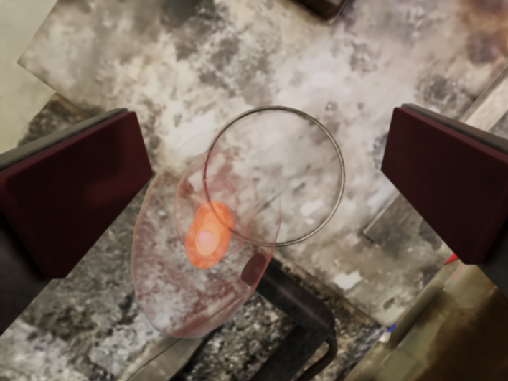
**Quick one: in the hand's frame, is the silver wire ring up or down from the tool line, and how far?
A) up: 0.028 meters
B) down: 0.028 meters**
B) down: 0.028 meters

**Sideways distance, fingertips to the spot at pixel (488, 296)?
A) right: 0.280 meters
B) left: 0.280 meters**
A) right: 0.280 meters

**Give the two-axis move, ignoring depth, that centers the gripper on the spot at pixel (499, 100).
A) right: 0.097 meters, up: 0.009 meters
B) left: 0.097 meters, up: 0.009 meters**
A) right: 0.097 meters, up: 0.009 meters

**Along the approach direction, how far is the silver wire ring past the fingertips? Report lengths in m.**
0.012 meters

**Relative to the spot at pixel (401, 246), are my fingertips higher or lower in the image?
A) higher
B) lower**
A) higher

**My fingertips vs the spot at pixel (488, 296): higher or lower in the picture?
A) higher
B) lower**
A) higher

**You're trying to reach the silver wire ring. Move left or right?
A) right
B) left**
A) right

